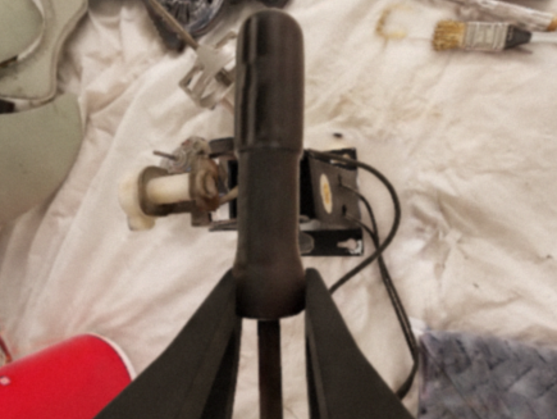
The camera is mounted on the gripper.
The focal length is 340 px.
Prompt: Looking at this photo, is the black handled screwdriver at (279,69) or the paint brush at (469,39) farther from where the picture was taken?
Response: The paint brush is further.

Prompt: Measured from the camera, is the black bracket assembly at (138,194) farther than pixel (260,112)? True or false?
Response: True.

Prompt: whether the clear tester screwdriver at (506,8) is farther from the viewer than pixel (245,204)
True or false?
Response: True.

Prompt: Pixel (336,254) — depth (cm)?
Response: Approximately 35cm.

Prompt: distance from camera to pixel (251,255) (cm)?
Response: Maybe 9cm.

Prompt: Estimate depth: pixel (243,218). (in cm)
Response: Close to 9cm.

